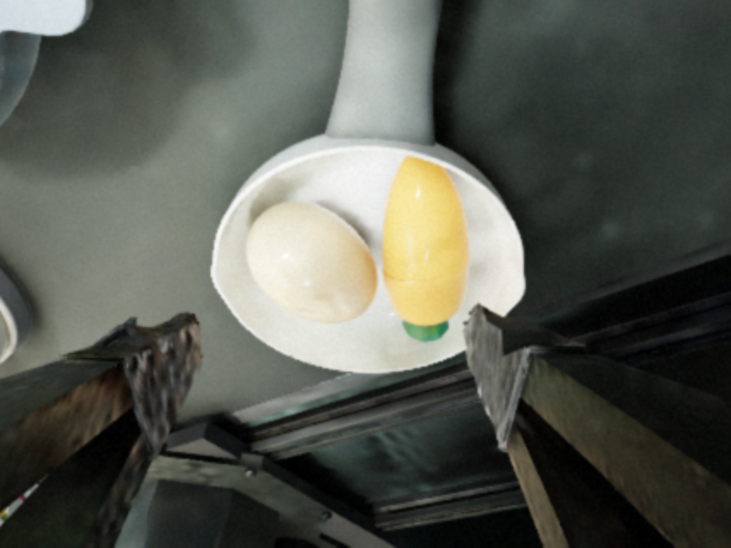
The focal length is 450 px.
Which is farther out, the surface at (x=493, y=235) or the surface at (x=103, y=52)?
The surface at (x=493, y=235).
Which object has the greater depth, the round food near (x=339, y=268) or the surface at (x=26, y=506)?
The round food near (x=339, y=268).
Order the surface at (x=543, y=303) and the surface at (x=278, y=214) by distance to the camera: which is closest?
The surface at (x=278, y=214).
